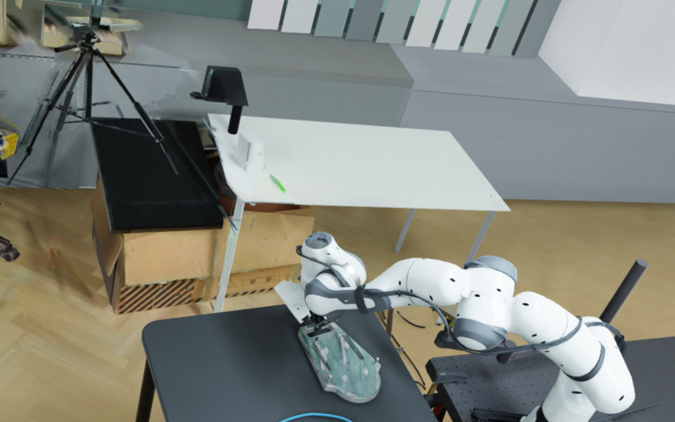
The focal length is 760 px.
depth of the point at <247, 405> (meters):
1.93
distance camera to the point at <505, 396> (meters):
2.15
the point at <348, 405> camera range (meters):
2.01
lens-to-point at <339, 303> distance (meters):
1.84
